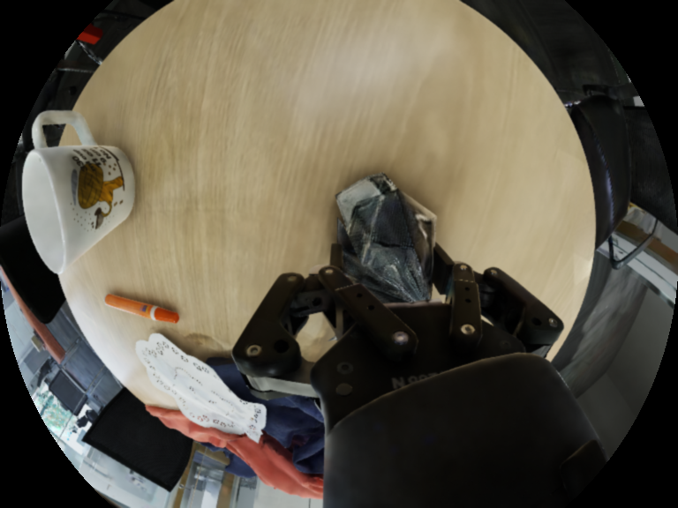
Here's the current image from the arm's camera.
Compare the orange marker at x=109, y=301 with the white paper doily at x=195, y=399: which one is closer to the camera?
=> The orange marker.
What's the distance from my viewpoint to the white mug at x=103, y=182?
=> About 4.0 inches.
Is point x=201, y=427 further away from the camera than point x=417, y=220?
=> Yes.
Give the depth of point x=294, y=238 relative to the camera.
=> About 6.6 inches.
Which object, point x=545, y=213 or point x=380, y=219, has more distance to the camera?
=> Point x=545, y=213.
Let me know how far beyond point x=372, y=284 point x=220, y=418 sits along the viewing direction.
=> About 4.8 inches.
